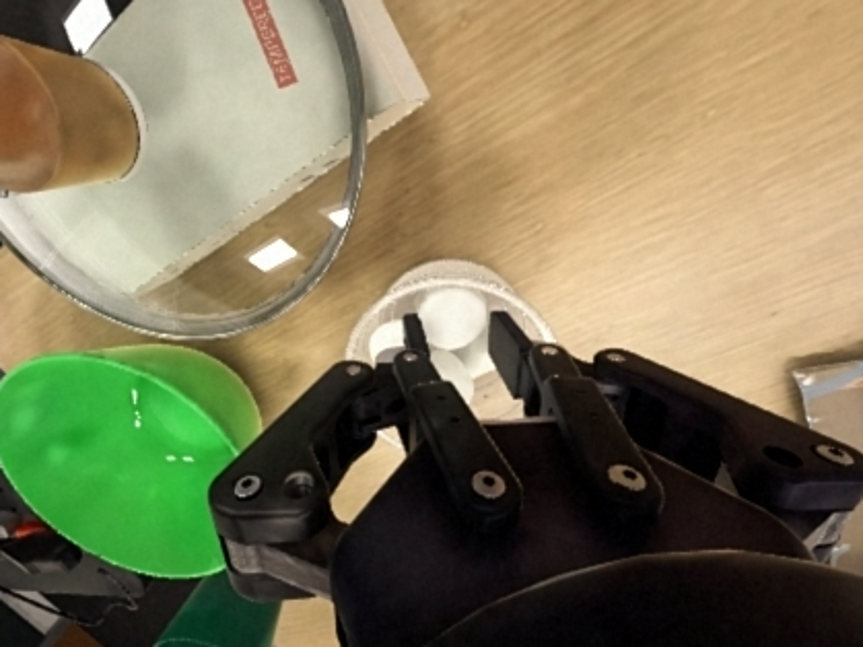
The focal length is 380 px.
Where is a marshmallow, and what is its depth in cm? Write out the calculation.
Position in the image: (462, 314)
Opposite edges: (422, 319), (487, 319)
Size in pixels = 487 − 422 = 65 px
Physical size ≈ 2.6 cm
Depth = focal length × physical size / size in pixels = 380 × 2.6 / 65 = 15.2 cm
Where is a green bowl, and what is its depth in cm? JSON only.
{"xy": [145, 474], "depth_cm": 27.3}
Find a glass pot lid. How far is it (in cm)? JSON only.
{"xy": [122, 159], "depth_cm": 11.4}
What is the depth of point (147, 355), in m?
0.200
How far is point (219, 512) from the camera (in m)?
0.073
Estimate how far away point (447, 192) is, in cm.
19.3
